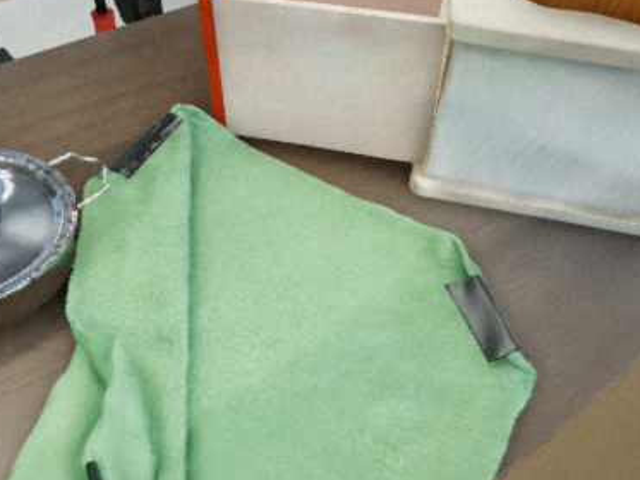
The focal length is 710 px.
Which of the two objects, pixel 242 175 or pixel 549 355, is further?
pixel 242 175

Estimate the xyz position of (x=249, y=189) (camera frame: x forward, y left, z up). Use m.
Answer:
(0.400, 0.039, 0.028)

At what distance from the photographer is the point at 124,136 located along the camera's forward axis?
1.385 ft

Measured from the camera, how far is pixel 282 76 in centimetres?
39.0

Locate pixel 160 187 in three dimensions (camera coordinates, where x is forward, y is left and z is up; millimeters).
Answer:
(379, 85, 28)

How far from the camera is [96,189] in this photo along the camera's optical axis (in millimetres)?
380

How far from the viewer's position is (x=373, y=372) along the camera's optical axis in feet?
1.065

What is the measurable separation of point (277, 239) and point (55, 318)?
0.117 metres

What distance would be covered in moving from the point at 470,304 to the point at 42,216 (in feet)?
0.694

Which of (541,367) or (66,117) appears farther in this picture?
(66,117)

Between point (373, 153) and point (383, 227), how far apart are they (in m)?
0.051

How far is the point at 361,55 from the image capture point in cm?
37.0

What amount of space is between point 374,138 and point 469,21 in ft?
0.315

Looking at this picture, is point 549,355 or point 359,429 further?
point 549,355

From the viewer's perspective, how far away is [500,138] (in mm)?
378

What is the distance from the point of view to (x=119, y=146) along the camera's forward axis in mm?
416

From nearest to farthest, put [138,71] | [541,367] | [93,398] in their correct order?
[93,398] → [541,367] → [138,71]

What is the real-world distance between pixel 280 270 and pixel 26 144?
171mm

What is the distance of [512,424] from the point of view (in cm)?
31.3

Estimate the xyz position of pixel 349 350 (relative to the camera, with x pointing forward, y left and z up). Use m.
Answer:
(0.333, -0.014, -0.052)

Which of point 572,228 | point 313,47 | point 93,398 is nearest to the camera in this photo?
point 93,398

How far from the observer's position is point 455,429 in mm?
309

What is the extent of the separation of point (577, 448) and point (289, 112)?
27.9cm
